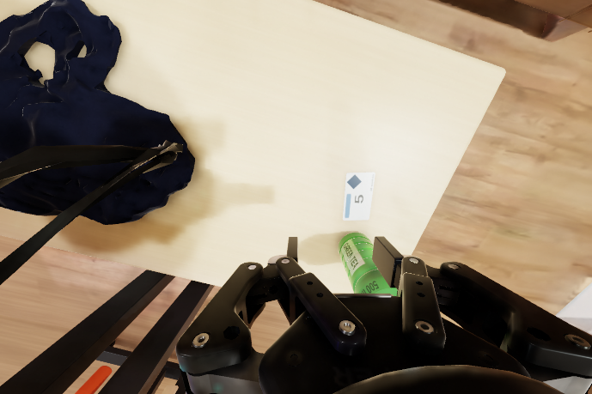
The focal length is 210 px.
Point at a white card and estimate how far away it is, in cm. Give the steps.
Position in the image: (361, 184)
Edges: (356, 219), (360, 172)
Size in the image = sqrt((360 - 356)**2 + (219 - 172)**2) = 47 px
Actual size ~ 8.4 cm
Depth = focal length * actual size / size in the image = 210 * 8.4 / 47 = 37.5 cm
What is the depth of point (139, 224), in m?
0.392
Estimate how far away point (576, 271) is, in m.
0.917
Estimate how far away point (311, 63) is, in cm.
30.4
